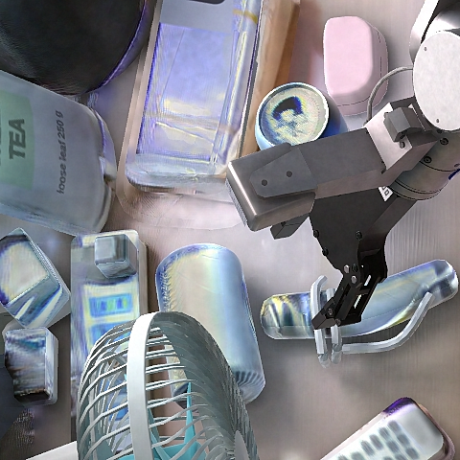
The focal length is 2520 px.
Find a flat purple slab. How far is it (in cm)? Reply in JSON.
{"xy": [182, 95], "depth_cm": 198.1}
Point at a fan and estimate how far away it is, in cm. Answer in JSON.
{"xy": [233, 422], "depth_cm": 164.7}
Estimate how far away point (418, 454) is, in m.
1.843
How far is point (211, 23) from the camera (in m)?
2.001
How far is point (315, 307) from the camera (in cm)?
186.7
